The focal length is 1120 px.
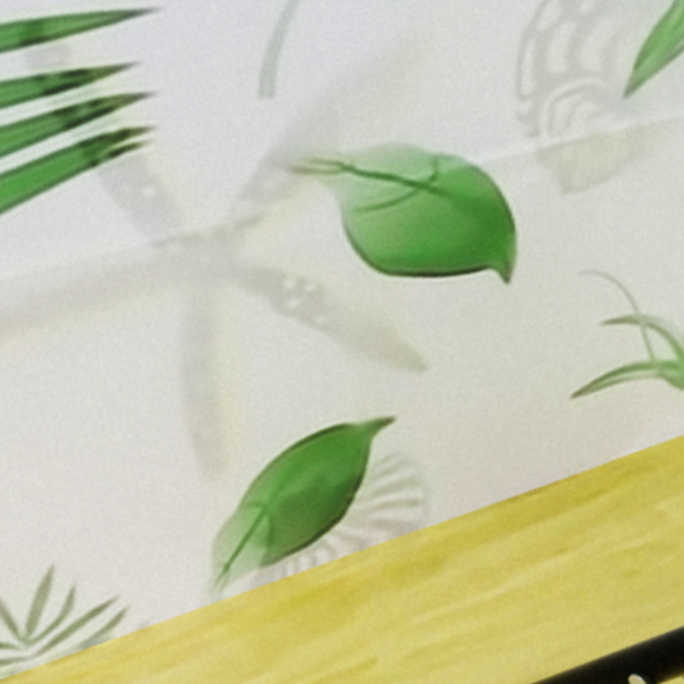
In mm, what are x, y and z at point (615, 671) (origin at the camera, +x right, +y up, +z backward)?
(106, -128, -432)

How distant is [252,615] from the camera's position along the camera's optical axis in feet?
1.85

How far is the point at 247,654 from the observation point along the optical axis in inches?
21.48

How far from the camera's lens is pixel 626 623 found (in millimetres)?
529

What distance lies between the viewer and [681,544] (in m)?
0.56

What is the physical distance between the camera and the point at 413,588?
0.56m

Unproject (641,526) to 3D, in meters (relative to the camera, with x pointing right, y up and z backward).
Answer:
(0.155, -0.096, -0.575)

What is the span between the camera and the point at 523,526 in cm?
58.6

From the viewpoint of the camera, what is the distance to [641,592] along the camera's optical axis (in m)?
0.54

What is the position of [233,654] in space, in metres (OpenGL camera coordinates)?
(-0.052, -0.150, -0.547)

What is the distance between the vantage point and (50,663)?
0.56 meters

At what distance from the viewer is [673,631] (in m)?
0.41
